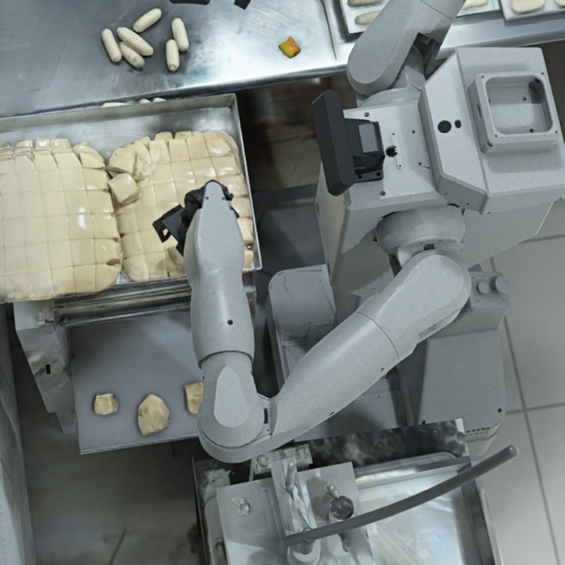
Q: What depth would a depth sensor at the camera report for pixel (89, 383)?
A: 11.8 feet.
Q: How far back from the lens is the cream dough cube at pixel (124, 187)?
A: 10.7 feet.
Q: closest to cam between pixel (71, 277) and pixel (104, 60)?
A: Pixel (71, 277).
Q: How much is the distance from the cream dough cube at pixel (124, 187) to pixel (87, 286)?
A: 0.7 feet.
Q: distance camera pixel (357, 455)
A: 11.4 feet.
